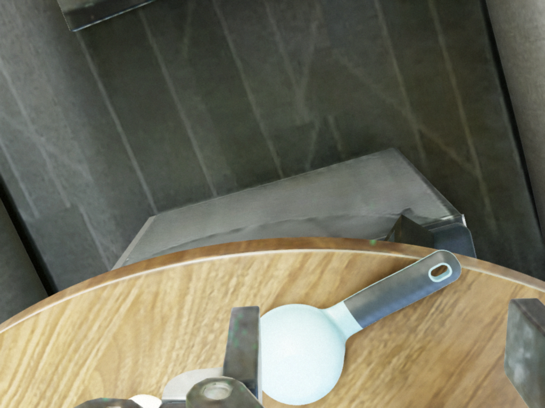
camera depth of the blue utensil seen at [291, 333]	37 centimetres
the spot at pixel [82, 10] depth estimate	123 centimetres
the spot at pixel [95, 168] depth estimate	144 centimetres
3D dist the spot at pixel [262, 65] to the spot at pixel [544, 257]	79 centimetres
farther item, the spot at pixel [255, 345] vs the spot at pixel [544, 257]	the spot at pixel [544, 257]
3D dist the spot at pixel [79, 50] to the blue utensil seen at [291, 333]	116 centimetres
